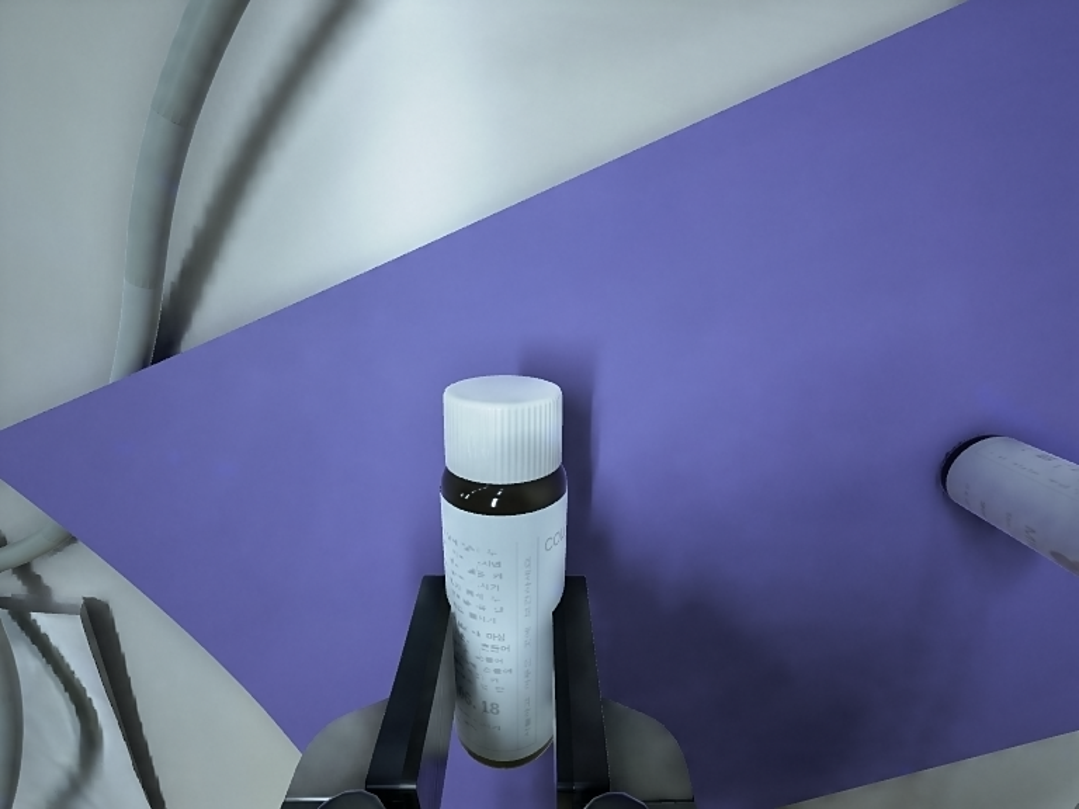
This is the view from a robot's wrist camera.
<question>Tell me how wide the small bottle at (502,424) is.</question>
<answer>It's about 2.2 cm across.</answer>
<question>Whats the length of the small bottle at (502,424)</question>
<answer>Somewhere around 7.8 cm.</answer>
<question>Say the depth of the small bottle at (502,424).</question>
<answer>That's 7.2 cm.</answer>
